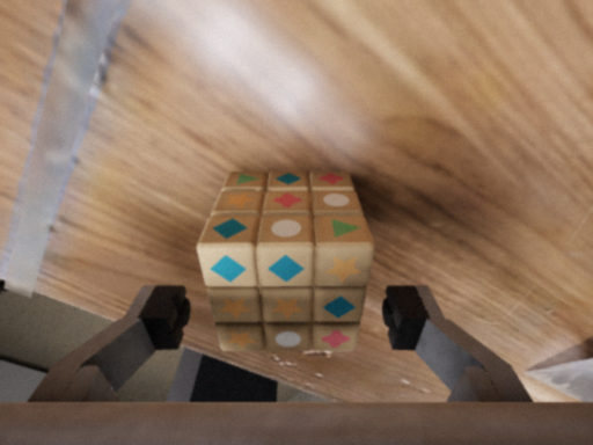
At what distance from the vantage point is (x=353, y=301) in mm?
106

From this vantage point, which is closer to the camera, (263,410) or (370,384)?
(263,410)

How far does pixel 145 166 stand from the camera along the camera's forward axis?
13.7 centimetres

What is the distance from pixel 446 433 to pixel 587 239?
163 mm

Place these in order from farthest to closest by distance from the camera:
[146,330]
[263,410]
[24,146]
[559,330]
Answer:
[559,330], [24,146], [146,330], [263,410]

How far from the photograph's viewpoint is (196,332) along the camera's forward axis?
20.5 cm

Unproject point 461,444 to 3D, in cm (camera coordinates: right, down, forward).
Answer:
(3.4, 4.5, 6.1)

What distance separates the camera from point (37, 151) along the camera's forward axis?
13.3cm

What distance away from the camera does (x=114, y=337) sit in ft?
0.301

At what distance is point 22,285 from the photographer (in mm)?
180

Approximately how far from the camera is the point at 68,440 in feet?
0.202

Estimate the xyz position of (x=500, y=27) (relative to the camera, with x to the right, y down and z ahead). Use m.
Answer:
(0.073, -0.070, 0.107)

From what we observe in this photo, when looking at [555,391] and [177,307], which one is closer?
[177,307]

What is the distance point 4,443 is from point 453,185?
6.69 inches

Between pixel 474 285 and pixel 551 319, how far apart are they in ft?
0.228

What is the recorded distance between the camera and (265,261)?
0.311 ft

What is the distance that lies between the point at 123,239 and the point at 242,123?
93 millimetres
